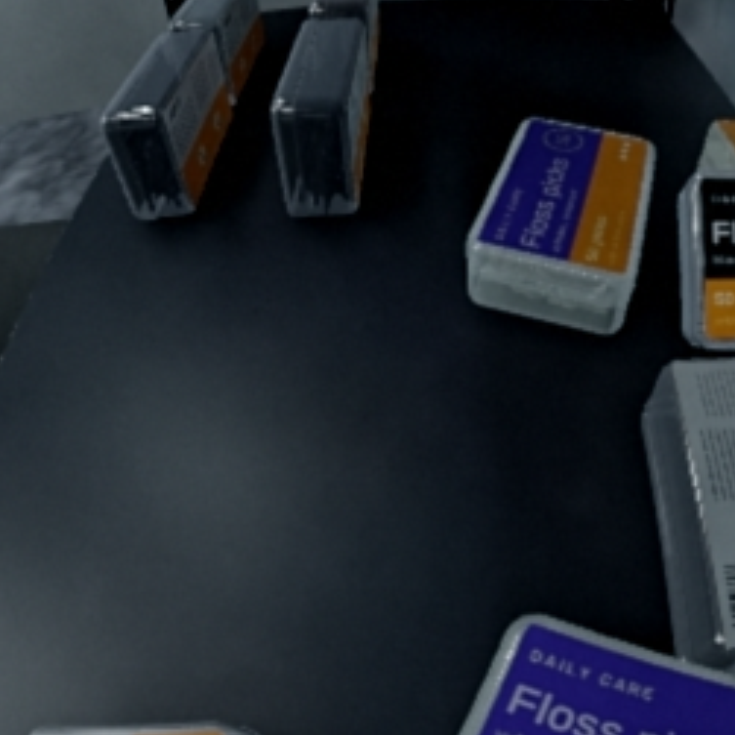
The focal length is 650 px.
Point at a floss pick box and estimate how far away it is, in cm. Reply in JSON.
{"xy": [557, 194], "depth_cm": 22.5}
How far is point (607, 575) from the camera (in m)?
0.163
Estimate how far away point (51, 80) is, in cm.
146.3
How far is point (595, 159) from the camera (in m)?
0.239
